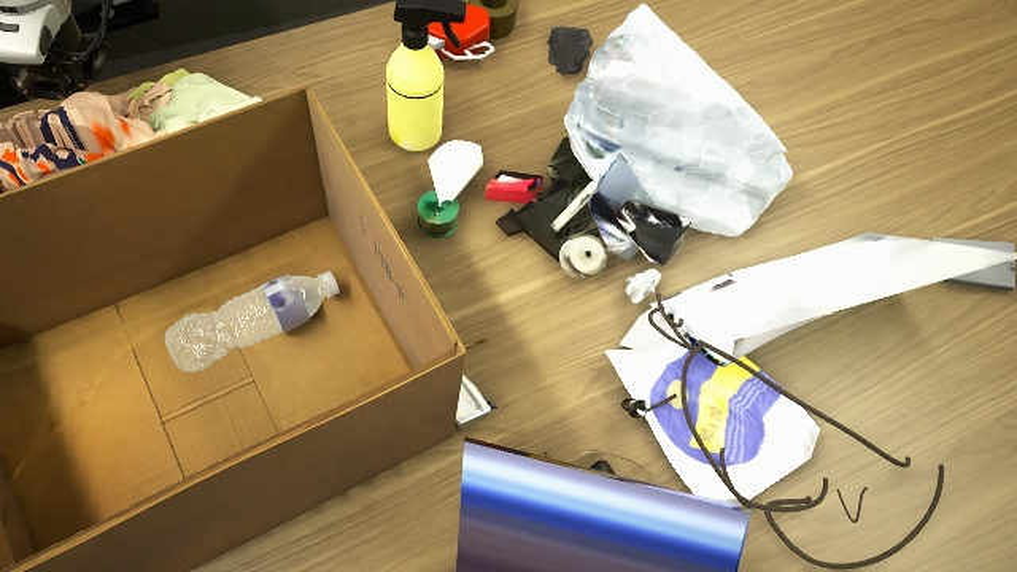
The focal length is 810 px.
| breadth of the white spool | 6.1cm |
| real length of the clear plastic water bottle @ column 229, row 324 | 19.5cm |
| width (the clear plastic water bottle @ column 229, row 324) | 6.0cm |
